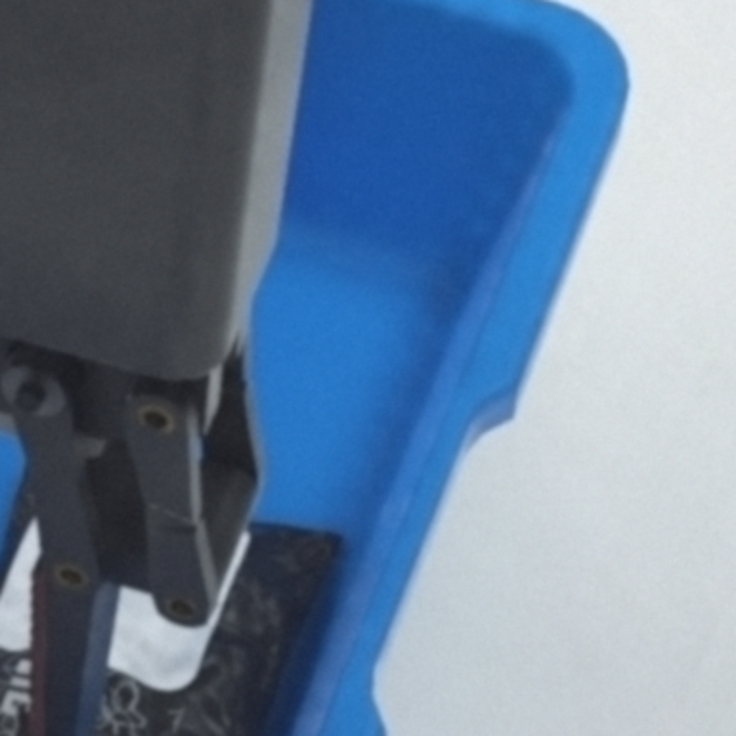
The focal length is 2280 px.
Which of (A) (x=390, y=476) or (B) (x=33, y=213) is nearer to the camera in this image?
(B) (x=33, y=213)

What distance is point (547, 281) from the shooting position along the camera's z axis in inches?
20.06

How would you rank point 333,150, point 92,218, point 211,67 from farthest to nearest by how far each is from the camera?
point 333,150
point 92,218
point 211,67

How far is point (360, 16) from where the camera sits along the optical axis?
0.566 m

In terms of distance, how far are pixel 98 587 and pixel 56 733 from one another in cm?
5.6

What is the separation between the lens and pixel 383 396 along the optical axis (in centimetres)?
58.9

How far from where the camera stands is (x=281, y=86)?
31.8cm

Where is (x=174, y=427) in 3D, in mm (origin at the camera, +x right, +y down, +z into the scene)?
(-30, 9, 350)

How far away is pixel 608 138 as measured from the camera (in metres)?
0.536

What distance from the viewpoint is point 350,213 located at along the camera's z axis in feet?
1.995

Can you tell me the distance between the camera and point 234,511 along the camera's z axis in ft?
1.286

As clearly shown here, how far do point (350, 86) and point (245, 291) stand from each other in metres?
0.249

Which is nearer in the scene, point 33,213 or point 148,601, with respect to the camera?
point 33,213

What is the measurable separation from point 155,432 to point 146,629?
172 millimetres

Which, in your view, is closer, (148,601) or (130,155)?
(130,155)

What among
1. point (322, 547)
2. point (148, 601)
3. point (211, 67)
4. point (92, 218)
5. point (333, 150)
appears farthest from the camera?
point (333, 150)

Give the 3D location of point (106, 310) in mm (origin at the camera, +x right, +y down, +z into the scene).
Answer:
(-38, -8, 329)

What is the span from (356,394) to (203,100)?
11.70 inches

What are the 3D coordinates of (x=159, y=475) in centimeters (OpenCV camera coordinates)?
(-3.3, 1.7, 35.9)

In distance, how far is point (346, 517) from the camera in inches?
22.34

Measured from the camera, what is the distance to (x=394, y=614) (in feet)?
1.508

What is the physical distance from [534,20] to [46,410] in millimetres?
239

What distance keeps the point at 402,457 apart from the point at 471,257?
0.063 meters
